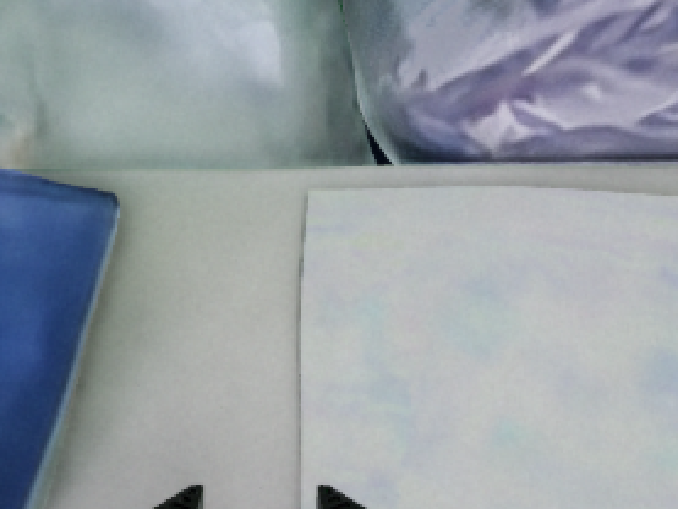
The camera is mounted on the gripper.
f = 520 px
Compared with the point at (373, 57), is the point at (383, 329) closer to the camera? Write 1 for yes and 0 for no. 1
I want to know how far the point at (331, 341) is from the point at (383, 436). (Unit: centimeters) 5.1
What's the z-distance of the point at (324, 312) from the camera, in centimeters? 25.7
How far back from the lens is the point at (419, 30), in centimeters? 27.8
For this image, determine the depth of the point at (375, 260). (Unit: centimeters) 26.7
Estimate depth: the point at (383, 436). (Unit: centimeters) 24.4
